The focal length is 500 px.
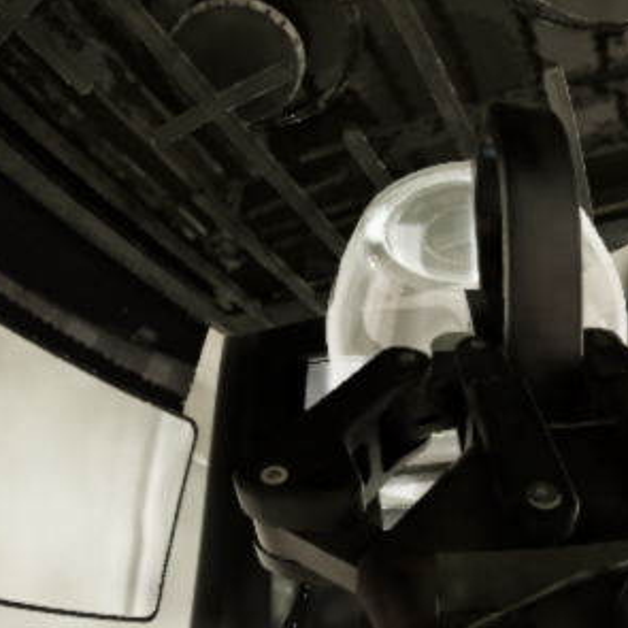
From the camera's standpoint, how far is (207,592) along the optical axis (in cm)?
37.3

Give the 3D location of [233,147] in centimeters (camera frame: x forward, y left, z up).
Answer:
(32.8, 5.7, 11.2)

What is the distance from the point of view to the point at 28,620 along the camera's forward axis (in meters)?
0.347

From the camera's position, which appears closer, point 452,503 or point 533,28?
point 452,503

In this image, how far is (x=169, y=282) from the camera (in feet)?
1.235

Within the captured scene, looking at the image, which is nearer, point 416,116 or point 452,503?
point 452,503

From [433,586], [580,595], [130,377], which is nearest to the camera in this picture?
[580,595]

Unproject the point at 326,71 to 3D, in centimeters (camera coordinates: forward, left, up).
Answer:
(26.5, -0.4, 13.8)

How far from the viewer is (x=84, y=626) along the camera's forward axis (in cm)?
39.2

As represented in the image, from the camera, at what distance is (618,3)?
0.174 meters

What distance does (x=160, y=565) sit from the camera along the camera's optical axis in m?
0.347

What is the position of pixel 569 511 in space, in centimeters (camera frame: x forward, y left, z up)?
(6.4, -3.7, -3.0)

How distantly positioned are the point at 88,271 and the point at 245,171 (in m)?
0.139

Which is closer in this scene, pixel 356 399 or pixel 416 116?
pixel 356 399

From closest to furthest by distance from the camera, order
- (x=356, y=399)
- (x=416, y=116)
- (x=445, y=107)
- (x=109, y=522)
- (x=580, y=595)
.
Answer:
(x=580, y=595) → (x=356, y=399) → (x=445, y=107) → (x=416, y=116) → (x=109, y=522)

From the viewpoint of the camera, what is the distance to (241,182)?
356mm

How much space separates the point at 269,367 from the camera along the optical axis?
1.443 ft

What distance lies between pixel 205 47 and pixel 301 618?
0.382m

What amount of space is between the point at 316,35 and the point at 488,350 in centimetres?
20.9

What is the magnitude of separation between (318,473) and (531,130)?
105 millimetres

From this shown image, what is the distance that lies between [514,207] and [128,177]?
279 millimetres

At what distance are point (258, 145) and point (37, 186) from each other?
15.6 cm

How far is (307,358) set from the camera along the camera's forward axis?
435mm
